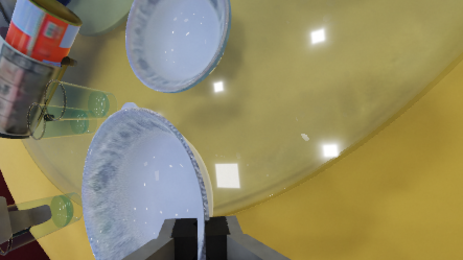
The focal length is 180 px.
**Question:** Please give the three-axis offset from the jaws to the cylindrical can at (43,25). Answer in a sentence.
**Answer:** You'd move 8.5 in to the left, 7.5 in up and 7.1 in forward.

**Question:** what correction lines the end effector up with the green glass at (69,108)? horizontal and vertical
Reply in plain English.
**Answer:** Needs 6.3 in to the left and 2.9 in up to point at the green glass at (69,108).

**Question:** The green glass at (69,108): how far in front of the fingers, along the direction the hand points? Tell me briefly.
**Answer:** About 5.6 in.

